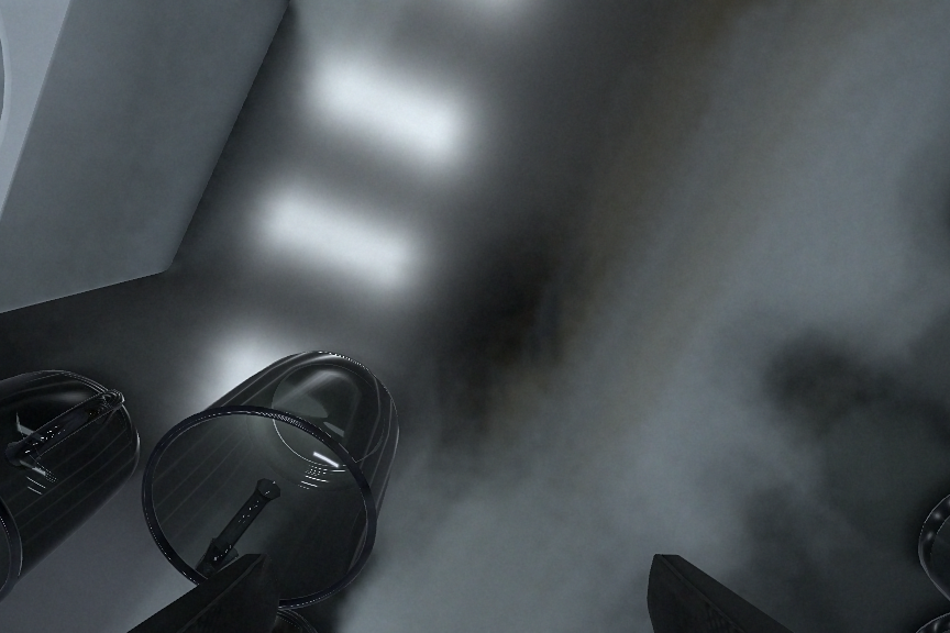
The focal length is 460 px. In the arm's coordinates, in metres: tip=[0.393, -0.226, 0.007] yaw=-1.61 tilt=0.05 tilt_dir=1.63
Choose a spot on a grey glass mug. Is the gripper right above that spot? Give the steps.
Grey glass mug: at (42, 461)
Where the gripper would land: (472, 430)
Offset right in the picture ≈ -0.112 m
Offset up in the picture ≈ 0.008 m, after correcting for the viewing angle (in raw pixels, the point is below the landing spot)
Picture right, in the arm's axes = (cos(yaw), sin(yaw)) = (cos(-1.61), sin(-1.61)) = (-0.039, -0.999)
Picture up, in the arm's axes = (-sin(yaw), cos(yaw)) = (0.999, -0.039)
Move = offset right × picture right + offset up × picture up = -0.112 × (-0.039, -0.999) + 0.008 × (0.999, -0.039) = (0.012, 0.112) m
New position = tip + move = (0.393, -0.226) + (0.012, 0.112) = (0.405, -0.114) m
Distance to move = √(0.012² + 0.112²) = 0.113 m
Lined up (within 0.02 m)? 0.113 ≥ 0.02, so no
